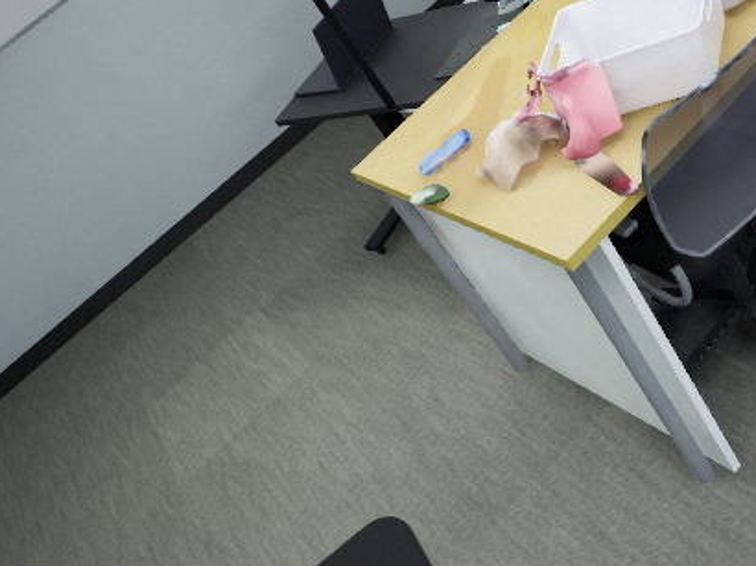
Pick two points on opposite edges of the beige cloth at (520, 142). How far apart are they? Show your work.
Physical size ~ 21.7 cm
Endpoints: (479, 176), (552, 117)
Apparent size = sqrt((552 - 479)**2 + (176 - 117)**2) = 94 px
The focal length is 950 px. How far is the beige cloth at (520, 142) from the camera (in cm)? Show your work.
Distance from the camera = focal length * physical size / apparent size = 950 * 21.7 / 94 = 219.3 cm
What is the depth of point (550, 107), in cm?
224.2
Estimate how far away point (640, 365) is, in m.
2.080
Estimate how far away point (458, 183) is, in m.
2.204
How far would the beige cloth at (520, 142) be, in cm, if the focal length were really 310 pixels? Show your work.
Distance from the camera = focal length * physical size / apparent size = 310 * 21.7 / 94 = 71.6 cm
